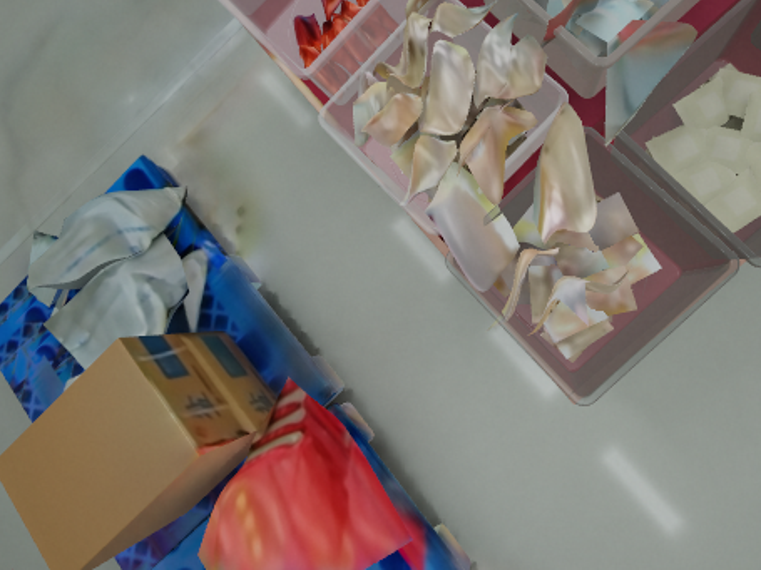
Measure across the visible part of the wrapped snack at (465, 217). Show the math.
True size: about 16.1 cm
Edges: (441, 180), (501, 270)
Apparent size = sqrt((501 - 441)^2 + (270 - 180)^2) = 108 px
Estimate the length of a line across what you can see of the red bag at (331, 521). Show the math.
True size: about 48.0 cm
Edges: (241, 469), (388, 554)
Apparent size = sqrt((388 - 241)^2 + (554 - 469)^2) = 170 px
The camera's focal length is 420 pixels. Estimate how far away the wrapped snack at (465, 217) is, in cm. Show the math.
Depth = focal length * true size / apparent size = 420 * 16.1 / 108 = 62.6 cm
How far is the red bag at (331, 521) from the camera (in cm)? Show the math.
Depth = focal length * true size / apparent size = 420 * 48.0 / 170 = 118.6 cm
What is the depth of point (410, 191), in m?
0.65
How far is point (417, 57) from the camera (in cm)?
65.5
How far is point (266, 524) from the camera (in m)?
1.13
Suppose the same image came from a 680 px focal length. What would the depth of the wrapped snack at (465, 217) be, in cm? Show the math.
Depth = focal length * true size / apparent size = 680 * 16.1 / 108 = 101.4 cm
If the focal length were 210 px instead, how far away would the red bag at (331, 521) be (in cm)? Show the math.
Depth = focal length * true size / apparent size = 210 * 48.0 / 170 = 59.3 cm
